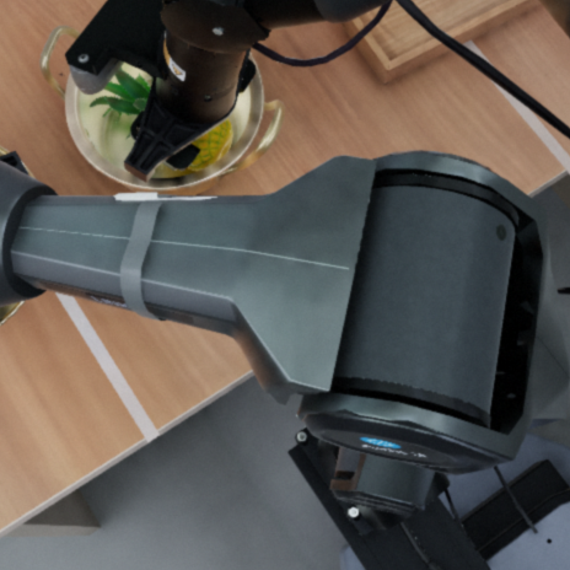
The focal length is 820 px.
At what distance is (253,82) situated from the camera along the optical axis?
0.69 m

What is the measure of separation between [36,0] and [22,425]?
40.6 cm

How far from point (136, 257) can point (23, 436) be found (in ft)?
1.44

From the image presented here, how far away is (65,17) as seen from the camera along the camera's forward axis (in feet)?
2.54

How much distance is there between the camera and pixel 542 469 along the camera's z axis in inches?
44.94

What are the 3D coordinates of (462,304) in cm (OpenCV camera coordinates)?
(5.5, 0.6, 25.9)

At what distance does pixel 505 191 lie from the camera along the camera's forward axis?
0.905 ft

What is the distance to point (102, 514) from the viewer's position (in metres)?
1.35

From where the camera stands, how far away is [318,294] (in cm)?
26.0

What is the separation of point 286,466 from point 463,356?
117.2cm

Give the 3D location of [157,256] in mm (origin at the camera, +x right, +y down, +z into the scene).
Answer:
(-43, -10, 275)

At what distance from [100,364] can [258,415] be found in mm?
757

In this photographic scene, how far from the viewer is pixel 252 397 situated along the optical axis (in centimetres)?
142.2

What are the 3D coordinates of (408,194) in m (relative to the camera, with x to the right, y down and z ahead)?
(0.040, -0.029, 0.269)

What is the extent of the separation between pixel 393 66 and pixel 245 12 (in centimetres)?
31.2

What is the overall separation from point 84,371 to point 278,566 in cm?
78.6

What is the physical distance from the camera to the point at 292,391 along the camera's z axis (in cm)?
26.3

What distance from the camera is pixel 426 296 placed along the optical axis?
25.7 centimetres
